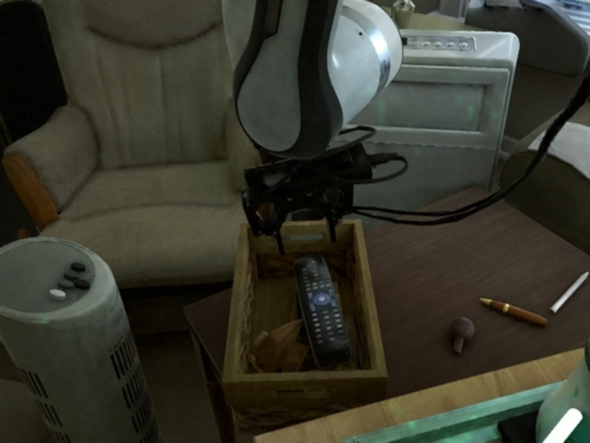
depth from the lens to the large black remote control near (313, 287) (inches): 31.0
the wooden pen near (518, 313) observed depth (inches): 32.8
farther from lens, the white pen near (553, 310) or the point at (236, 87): white pen near (553, 310)
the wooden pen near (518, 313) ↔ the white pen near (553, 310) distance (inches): 2.3
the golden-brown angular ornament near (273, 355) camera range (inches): 28.4
